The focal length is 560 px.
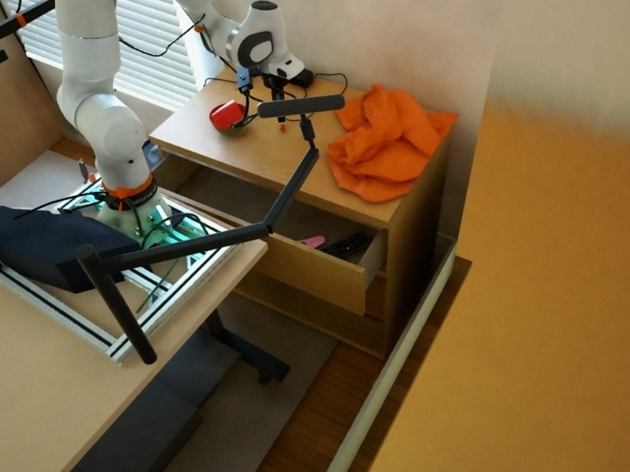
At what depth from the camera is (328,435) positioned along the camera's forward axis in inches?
74.32

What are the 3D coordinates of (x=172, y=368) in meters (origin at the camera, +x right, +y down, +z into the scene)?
(-0.489, 0.455, 1.936)

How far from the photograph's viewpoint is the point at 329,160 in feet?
5.249

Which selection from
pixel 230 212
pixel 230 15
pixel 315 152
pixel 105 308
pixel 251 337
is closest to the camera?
pixel 315 152

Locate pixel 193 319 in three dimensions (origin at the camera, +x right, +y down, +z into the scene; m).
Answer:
(-0.285, 0.196, 1.325)

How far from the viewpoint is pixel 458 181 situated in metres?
1.928

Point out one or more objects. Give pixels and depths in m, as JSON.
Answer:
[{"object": "orange blanket", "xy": [404, 147], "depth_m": 1.561}, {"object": "black remote control", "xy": [335, 248], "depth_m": 1.651}]

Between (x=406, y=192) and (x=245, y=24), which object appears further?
(x=406, y=192)

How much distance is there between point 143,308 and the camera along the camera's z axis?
53.33 inches

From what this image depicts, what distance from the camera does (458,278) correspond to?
2270 millimetres

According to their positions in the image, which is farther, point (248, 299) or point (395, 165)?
point (248, 299)

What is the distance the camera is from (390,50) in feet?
5.585

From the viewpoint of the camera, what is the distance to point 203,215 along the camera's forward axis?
5.088 ft

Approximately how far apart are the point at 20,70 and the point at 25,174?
50.0 centimetres

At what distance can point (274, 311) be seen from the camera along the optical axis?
2222 millimetres

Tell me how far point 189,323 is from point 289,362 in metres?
0.822

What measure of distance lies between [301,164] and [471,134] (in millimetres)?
854

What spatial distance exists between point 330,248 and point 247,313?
70.7 cm
